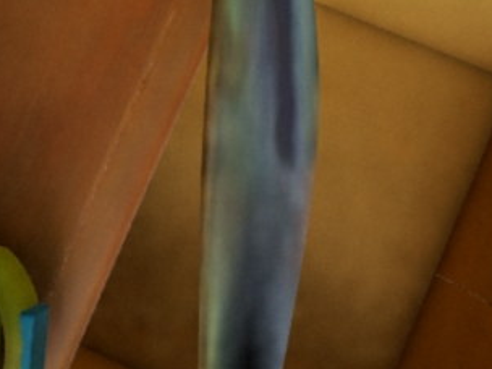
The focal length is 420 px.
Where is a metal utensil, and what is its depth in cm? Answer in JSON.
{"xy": [259, 141], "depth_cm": 6.6}
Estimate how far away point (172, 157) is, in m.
0.309
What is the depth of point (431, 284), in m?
0.299
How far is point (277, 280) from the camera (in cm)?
6.2
